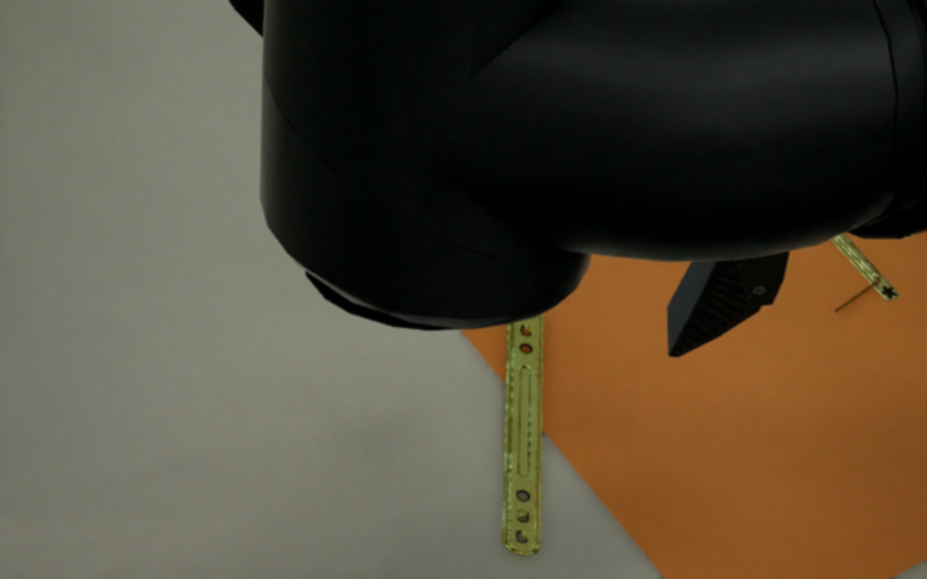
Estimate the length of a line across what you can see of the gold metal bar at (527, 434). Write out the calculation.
Actual span: about 1.6 cm
Edge pixels: (504, 434), (541, 435)
Span in the image = sqrt((541 - 504)^2 + (435 - 434)^2) = 37 px
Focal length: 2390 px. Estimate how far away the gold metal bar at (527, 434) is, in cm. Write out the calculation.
Distance = focal length * actual span / span in the image = 2390 * 1.6 / 37 = 103.4 cm
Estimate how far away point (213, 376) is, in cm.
100.3
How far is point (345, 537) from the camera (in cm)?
96.5
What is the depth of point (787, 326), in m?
1.108
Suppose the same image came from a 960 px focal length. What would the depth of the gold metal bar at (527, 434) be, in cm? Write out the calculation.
Distance = focal length * actual span / span in the image = 960 * 1.6 / 37 = 41.5 cm
